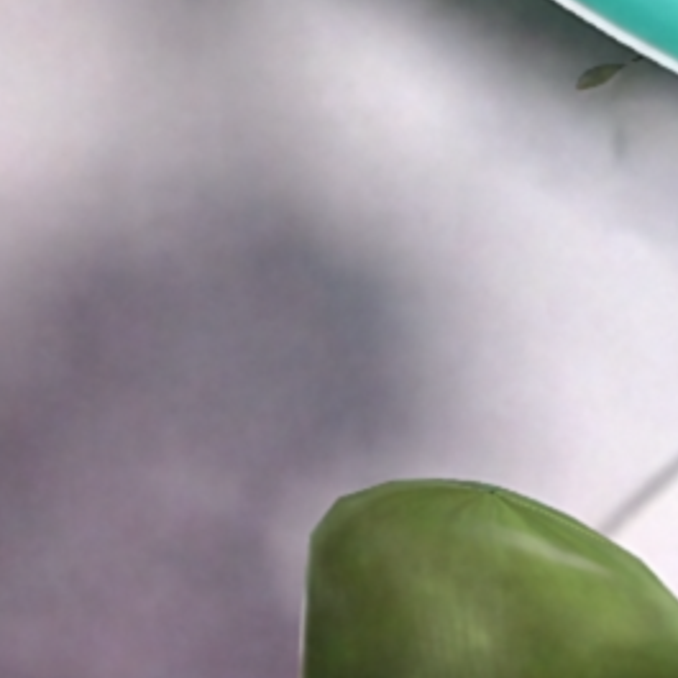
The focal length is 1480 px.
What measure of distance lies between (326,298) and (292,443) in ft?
0.120

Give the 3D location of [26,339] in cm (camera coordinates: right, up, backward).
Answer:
(-7.8, 0.0, -37.5)

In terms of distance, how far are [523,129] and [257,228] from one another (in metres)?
0.069

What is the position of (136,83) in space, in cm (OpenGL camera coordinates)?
(-5.1, 6.4, -38.6)

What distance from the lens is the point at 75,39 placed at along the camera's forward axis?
391mm

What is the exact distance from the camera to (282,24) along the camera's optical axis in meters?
0.384

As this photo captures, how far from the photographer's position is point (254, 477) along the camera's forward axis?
35.8 cm

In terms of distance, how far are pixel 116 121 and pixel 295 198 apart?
51 mm

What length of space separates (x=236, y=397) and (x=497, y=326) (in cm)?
6.6

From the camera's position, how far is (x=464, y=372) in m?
0.356

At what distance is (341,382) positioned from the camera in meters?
0.360

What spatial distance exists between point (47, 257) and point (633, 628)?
0.311 meters

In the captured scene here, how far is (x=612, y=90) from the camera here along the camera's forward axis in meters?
0.367

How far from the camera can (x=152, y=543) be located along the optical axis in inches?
14.10

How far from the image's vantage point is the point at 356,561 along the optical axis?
0.085m

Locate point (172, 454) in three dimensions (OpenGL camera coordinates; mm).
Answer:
(-41, -28, -362)

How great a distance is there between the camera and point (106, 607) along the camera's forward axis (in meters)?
0.356

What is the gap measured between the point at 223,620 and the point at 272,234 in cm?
9.5
